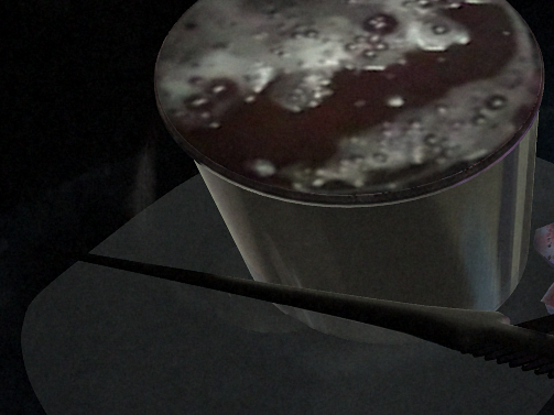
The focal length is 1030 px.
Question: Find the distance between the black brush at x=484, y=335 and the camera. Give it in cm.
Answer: I'd estimate 24.6 centimeters.

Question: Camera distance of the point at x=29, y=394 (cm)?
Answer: It's about 30.9 centimeters away.

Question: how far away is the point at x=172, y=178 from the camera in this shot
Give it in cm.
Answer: Close to 38.9 centimeters.

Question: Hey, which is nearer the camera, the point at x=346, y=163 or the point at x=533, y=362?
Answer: The point at x=533, y=362, by the look of it.

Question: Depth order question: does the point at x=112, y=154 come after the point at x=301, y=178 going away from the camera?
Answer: yes

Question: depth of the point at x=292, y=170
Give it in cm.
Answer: Around 29.7 centimeters.

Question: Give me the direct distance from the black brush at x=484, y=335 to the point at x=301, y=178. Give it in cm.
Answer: About 7.5 centimeters apart.

